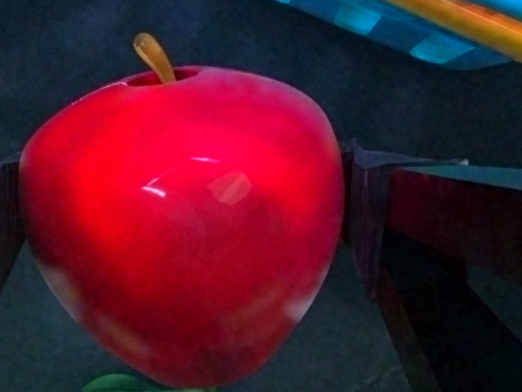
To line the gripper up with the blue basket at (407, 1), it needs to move 5.7 centimeters right.
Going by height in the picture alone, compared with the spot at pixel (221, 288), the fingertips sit higher.
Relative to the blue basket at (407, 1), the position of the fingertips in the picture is lower.
